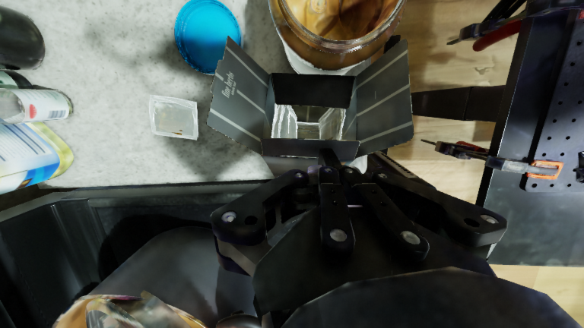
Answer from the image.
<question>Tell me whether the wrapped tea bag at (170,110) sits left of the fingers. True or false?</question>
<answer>True</answer>
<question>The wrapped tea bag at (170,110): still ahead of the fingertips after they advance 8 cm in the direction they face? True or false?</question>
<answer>True</answer>
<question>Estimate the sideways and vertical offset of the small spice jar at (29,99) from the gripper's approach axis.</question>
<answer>Left by 38 cm, then up by 3 cm</answer>
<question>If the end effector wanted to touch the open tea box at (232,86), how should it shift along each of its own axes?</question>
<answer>Left by 7 cm, then up by 5 cm, then forward by 2 cm</answer>
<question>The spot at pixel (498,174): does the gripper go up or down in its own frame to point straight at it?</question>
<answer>Down</answer>
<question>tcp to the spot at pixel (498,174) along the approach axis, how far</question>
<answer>14 cm</answer>
